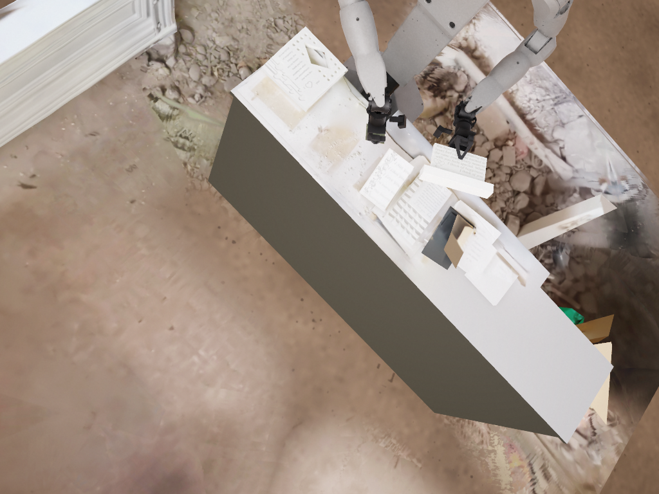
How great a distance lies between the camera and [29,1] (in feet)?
6.46

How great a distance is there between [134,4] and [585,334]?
277.9cm

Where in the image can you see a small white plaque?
(391,171)

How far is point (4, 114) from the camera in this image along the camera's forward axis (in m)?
2.25

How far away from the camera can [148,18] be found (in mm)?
2501

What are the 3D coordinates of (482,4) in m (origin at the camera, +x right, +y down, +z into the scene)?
(0.497, -0.784, 1.684)

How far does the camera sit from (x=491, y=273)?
6.565ft

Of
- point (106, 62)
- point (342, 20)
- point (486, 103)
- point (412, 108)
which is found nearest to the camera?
point (342, 20)

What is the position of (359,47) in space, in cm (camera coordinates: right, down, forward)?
(9.7, -64.4, 168.4)

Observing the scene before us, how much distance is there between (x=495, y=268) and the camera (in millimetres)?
2010

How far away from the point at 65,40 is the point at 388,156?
144.0 centimetres

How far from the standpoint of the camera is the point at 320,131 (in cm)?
190.6

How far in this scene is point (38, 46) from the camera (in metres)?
2.04

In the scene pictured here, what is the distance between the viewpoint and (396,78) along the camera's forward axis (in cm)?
228.1

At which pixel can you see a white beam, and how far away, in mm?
(527, 237), 3147 mm

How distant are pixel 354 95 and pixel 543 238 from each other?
66.13 inches

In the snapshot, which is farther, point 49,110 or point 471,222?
point 49,110

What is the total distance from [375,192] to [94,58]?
1.54m

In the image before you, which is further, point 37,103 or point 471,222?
point 37,103
